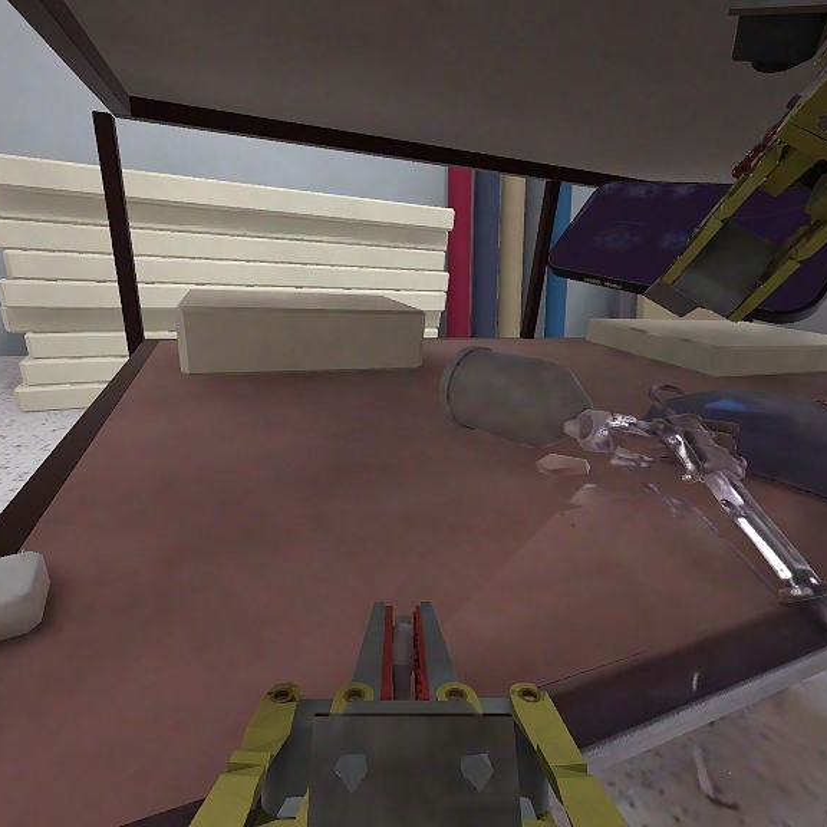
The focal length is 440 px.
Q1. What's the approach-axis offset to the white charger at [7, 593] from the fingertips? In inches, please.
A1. 1.4

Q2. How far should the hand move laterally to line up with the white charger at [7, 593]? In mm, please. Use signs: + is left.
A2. 194

